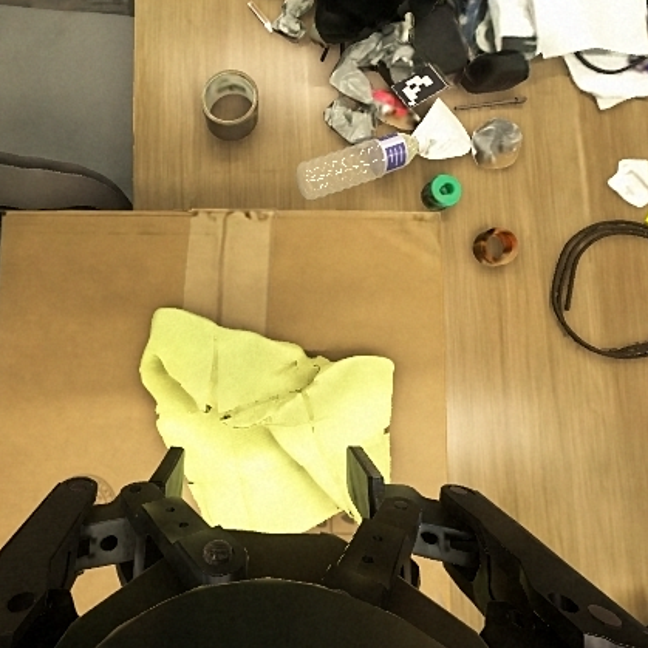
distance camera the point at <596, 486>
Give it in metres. 0.627 metres.
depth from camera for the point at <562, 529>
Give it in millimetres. 618 millimetres.
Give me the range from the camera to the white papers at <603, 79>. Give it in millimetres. 615 millimetres.
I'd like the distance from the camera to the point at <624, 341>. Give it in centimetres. 63.4 centimetres.
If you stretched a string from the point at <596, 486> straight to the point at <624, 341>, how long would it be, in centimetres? 22.2 centimetres.
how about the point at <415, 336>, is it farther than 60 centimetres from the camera No.
